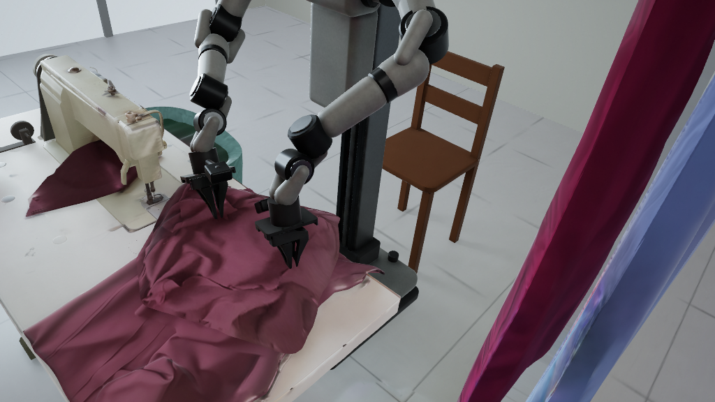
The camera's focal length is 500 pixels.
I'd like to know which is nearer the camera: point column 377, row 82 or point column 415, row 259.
point column 377, row 82

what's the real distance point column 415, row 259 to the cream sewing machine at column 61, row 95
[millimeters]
1375

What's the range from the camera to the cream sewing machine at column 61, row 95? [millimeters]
1157

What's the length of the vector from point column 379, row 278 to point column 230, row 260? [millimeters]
915

